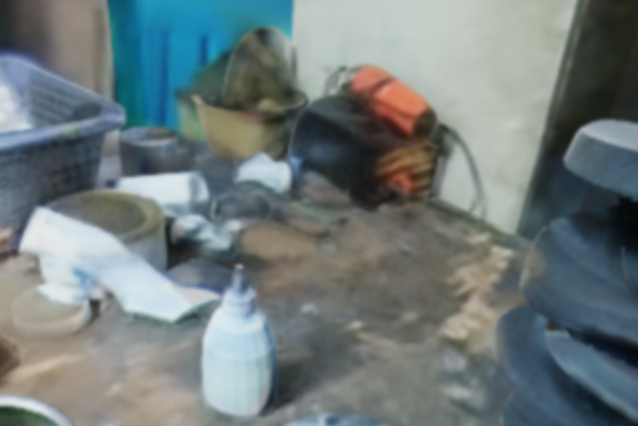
In reality, the white squeeze bottle near (247, 349) is 46 mm wide.
Seen from the camera, the white squeeze bottle near (247, 349) lies at a depth of 353 mm.
